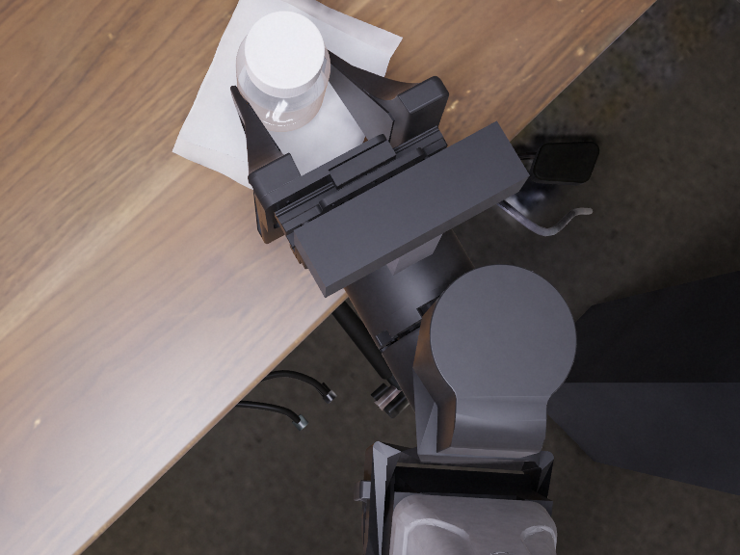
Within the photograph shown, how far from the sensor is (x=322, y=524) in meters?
1.490

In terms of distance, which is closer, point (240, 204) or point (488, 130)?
point (488, 130)

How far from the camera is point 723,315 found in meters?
0.987

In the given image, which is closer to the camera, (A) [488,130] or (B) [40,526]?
(A) [488,130]

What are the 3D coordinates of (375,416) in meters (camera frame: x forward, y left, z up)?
(1.507, -0.007, -0.174)

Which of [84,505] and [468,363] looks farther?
[84,505]

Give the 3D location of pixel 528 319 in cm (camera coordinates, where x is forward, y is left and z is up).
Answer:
(46.0, -6.0, -1.6)

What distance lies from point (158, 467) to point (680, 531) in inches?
41.68

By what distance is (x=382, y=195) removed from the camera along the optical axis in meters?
0.460

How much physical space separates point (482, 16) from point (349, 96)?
109 millimetres

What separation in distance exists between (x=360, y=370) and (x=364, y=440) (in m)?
0.088

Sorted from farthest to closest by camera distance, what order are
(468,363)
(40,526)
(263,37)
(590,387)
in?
1. (590,387)
2. (40,526)
3. (263,37)
4. (468,363)

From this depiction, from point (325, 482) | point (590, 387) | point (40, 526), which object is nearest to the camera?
point (40, 526)

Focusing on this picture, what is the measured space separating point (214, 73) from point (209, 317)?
13.0cm

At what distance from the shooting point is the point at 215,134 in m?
0.640

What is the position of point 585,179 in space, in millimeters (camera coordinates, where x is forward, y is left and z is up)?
(1530, -273, 124)

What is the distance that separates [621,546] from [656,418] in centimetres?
49.2

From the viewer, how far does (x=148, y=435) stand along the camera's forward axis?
626mm

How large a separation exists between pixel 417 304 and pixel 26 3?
282mm

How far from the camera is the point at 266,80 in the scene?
1.811 feet

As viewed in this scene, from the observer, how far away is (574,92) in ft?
5.141

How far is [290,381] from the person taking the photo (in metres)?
1.502

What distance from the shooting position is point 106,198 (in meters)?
0.635
